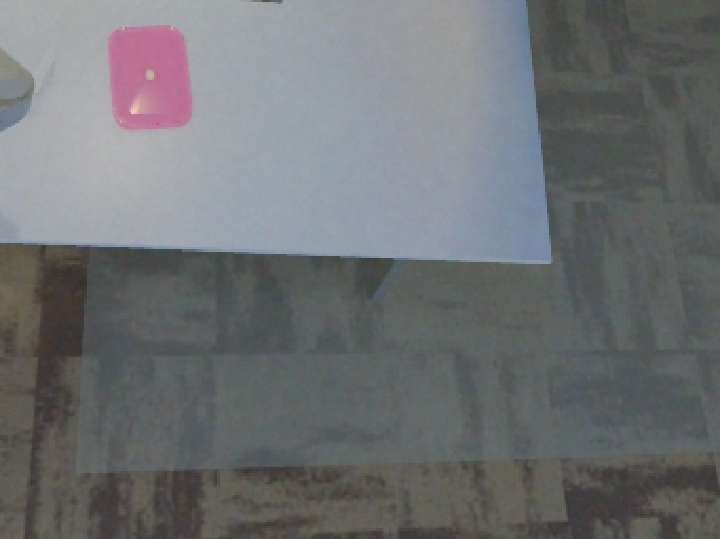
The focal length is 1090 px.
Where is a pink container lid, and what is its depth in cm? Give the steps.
Location: (144, 77)
Edges: (110, 80), (189, 74)
Size in the image = sqrt((189 - 110)**2 + (80 - 74)**2) = 79 px
Actual size ~ 16.8 cm
Distance = focal length * actual size / size in the image = 1090 * 16.8 / 79 = 231.8 cm
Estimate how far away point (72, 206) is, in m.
2.189
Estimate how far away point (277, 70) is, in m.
2.422
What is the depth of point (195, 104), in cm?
234.4
